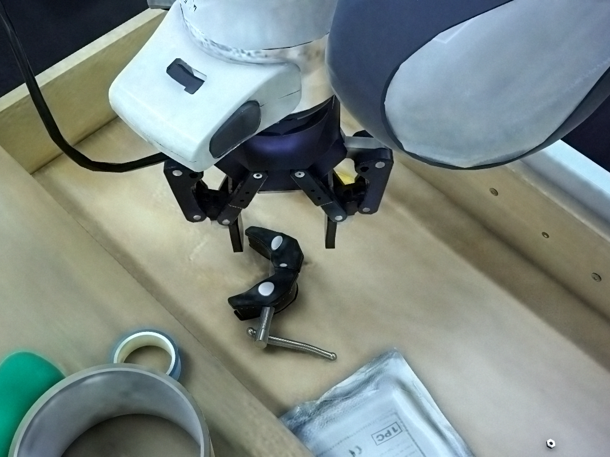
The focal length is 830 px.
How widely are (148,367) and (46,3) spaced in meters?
1.679

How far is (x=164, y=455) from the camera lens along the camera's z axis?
1.331 ft

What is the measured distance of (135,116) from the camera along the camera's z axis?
0.396 meters

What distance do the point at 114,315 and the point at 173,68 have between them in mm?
139

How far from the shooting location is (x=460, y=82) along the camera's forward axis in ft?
0.889

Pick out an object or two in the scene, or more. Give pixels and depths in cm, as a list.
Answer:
- tape roll [34, 434]: 36.7 cm
- small black clamp [278, 252]: 62.4 cm

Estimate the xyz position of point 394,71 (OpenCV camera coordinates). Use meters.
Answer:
(0.030, -0.052, 0.276)

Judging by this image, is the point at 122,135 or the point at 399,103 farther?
the point at 122,135

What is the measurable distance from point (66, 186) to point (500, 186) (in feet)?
1.147

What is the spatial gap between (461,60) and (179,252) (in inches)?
16.42

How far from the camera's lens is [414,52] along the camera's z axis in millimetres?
270

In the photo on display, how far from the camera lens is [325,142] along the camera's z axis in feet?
1.538

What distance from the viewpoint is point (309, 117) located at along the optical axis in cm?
44.1

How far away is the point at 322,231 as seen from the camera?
0.662 metres

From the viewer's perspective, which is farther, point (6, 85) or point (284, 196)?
point (6, 85)

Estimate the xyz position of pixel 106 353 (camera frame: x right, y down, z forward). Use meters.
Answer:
(-0.105, 0.066, 0.436)

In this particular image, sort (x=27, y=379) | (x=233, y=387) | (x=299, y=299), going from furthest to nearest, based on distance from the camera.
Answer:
1. (x=299, y=299)
2. (x=233, y=387)
3. (x=27, y=379)

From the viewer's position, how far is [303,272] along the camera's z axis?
0.641m
